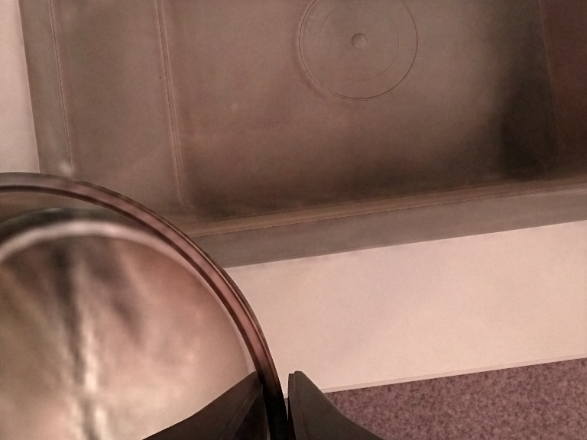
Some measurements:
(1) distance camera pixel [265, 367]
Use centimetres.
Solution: 8.3 cm
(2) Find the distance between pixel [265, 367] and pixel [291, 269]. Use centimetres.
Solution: 9.2 cm
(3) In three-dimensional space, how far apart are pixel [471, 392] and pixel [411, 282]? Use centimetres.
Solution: 73.1 cm
